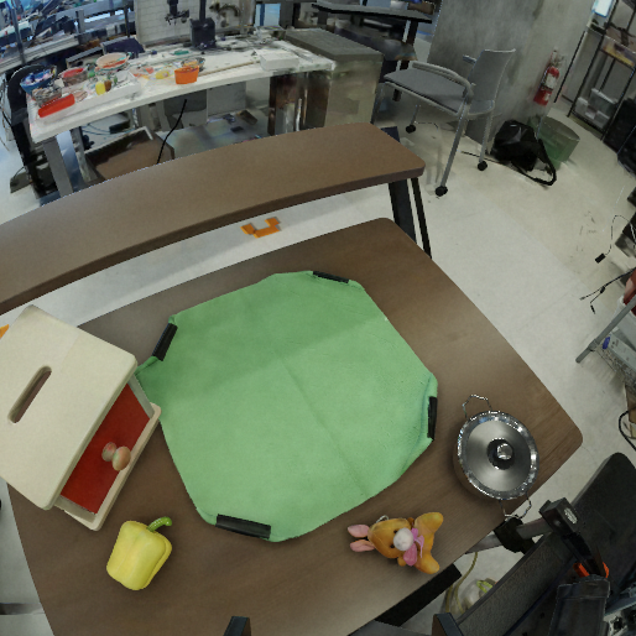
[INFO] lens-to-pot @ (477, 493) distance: 37cm
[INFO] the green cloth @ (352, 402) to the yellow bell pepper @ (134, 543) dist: 26cm
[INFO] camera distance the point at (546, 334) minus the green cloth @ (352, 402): 105cm
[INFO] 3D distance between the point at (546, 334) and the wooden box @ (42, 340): 166cm
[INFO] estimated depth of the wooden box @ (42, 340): 32cm
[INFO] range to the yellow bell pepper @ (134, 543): 28cm
